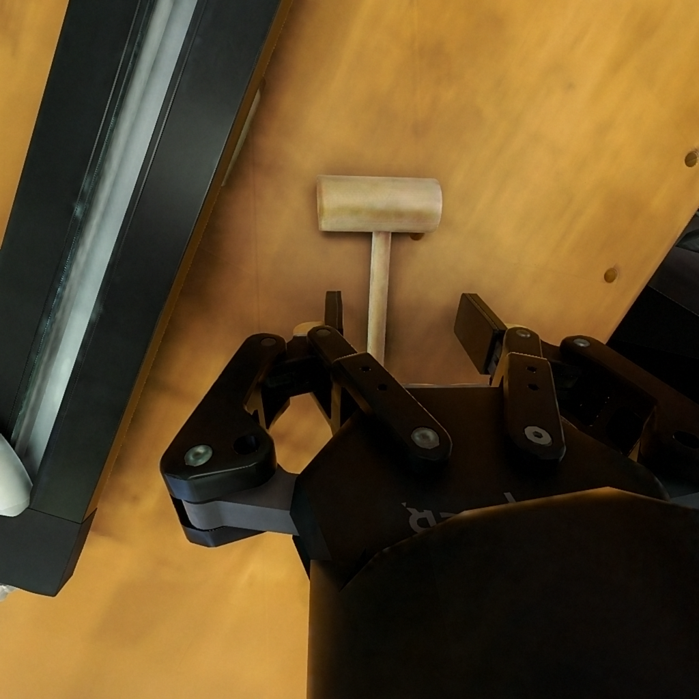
**Which is nearer in depth, the wooden mallet @ column 343, row 198 or pixel column 470, row 603?**
It looks like pixel column 470, row 603 is nearer.

**Depth of pixel column 560, row 348 minus depth of pixel column 596, row 619?**
Estimated 9.1 cm.

**How far does pixel column 112, row 457 lie from the point of view of this shot?**
The depth is 17.4 cm.

**Which sits further from the lens, pixel column 102, row 81 or pixel column 39, row 387?**
Looks like pixel column 39, row 387.

**Give me the depth of pixel column 23, row 463.**
17.3 cm from the camera.

**What's the 3D distance pixel column 23, row 463 to pixel column 102, row 81?**
My estimate is 18.0 cm.

**How far would I have to move to get from pixel column 112, row 457 to the wooden mallet @ column 343, row 198 in a straight line?**
Just about 17.4 cm.

